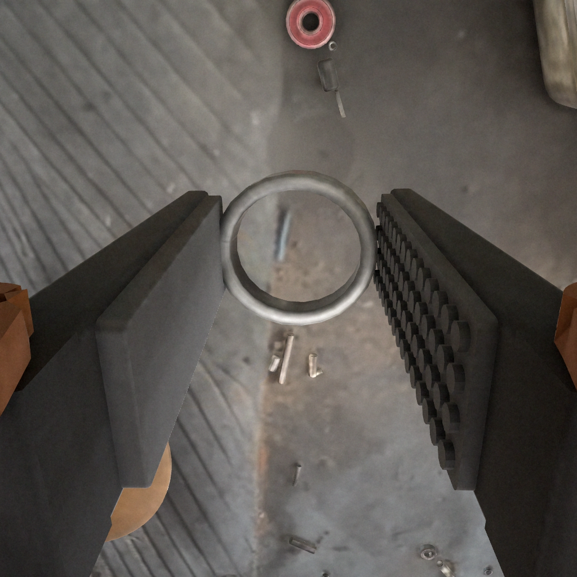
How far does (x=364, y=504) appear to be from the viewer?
29.2 cm

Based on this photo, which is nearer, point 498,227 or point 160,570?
point 498,227

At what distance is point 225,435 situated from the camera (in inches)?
10.95

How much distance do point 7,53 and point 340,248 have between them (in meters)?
0.161

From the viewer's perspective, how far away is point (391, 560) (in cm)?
30.7

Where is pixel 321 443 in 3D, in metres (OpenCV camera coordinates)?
(0.018, 0.084, 0.277)

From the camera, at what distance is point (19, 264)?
9.68 inches

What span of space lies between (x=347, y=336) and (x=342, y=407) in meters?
0.041

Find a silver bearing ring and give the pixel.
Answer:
[333, 192]

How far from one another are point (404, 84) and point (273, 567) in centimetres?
28.0

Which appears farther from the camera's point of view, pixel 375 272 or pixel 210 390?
pixel 210 390

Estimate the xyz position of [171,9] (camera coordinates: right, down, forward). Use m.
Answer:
(-0.046, -0.110, 0.202)

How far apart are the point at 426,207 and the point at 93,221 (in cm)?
18.7

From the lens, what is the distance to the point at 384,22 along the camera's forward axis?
0.201 m

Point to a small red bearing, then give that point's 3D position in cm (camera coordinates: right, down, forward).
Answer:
(293, 12), at (0.2, -10.6, 19.6)

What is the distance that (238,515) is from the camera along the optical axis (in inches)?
11.79

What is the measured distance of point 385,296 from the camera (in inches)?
3.79

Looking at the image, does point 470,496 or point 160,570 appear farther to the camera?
point 160,570

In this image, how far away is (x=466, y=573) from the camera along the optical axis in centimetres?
30.9
